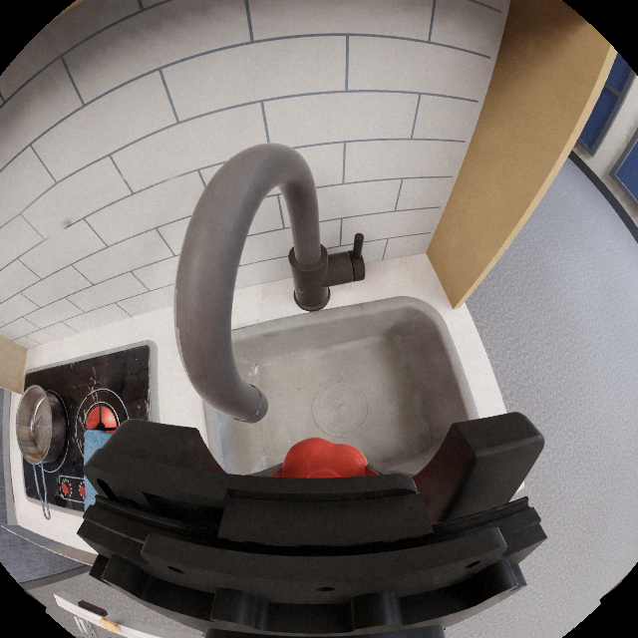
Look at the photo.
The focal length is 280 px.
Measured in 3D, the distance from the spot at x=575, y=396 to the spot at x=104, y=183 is 57.6 in.
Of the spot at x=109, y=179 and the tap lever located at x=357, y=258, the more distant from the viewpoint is the tap lever located at x=357, y=258.
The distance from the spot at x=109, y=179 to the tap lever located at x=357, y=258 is 8.0 in.
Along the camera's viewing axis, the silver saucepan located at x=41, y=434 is 8.0 in out.
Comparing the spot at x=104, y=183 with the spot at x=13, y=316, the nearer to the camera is the spot at x=104, y=183.
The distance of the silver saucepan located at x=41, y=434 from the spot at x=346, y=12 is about 19.5 in.
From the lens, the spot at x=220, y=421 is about 9.0 in away.
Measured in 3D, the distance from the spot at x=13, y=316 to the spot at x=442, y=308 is 20.2 in.
